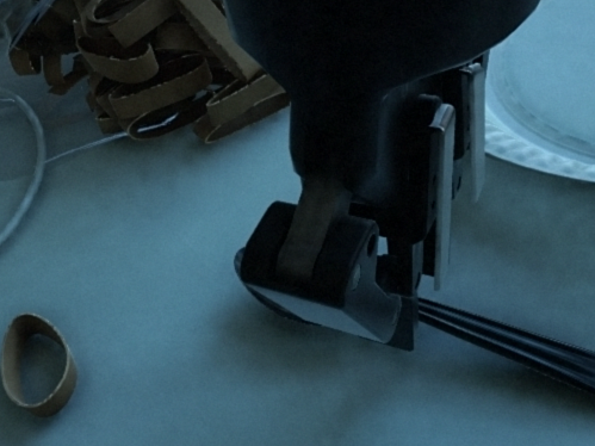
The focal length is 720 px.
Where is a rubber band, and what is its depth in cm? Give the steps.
Position in the image: (14, 333)
Opposite edges: (2, 381), (68, 348)
Span in pixels = √((68 − 2)² + (381 − 348)²) = 74 px
True span ≈ 2.9 cm
Depth = focal length × true span ÷ span in pixels = 720 × 2.9 ÷ 74 = 28.2 cm
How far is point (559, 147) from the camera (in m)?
0.312
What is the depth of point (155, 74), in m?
0.375
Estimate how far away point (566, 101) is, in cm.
32.5
